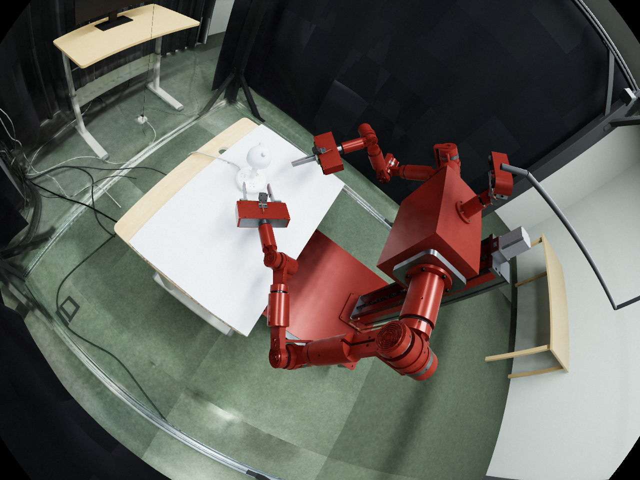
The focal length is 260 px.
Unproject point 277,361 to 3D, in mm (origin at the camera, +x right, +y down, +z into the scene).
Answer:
(-109, 311, 605)

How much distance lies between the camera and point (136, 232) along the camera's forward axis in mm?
727

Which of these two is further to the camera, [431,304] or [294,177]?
[294,177]

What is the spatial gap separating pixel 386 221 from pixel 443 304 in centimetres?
122.2

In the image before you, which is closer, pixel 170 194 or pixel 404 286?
pixel 404 286

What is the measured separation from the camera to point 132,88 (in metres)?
1.530

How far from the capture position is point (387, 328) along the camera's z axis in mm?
468

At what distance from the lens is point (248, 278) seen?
2.705 ft

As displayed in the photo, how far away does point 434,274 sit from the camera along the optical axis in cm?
54.1

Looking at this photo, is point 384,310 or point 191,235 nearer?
point 191,235

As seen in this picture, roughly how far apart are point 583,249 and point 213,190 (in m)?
1.156

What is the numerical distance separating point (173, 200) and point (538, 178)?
6.027ft

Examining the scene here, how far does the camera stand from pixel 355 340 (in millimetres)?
513

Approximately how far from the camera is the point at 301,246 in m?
0.961

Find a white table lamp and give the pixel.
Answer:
[261,160]

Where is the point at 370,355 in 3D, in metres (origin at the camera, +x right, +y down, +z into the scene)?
(0.099, 0.227, 0.467)

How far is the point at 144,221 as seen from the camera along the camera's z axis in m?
0.753

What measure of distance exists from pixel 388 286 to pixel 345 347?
2.197 feet
